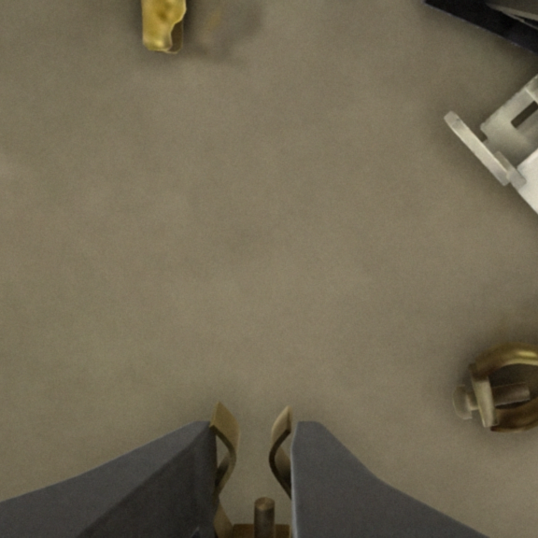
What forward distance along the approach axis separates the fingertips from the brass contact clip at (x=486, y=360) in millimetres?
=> 20
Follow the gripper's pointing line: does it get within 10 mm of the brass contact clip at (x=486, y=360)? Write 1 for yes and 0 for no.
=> 0
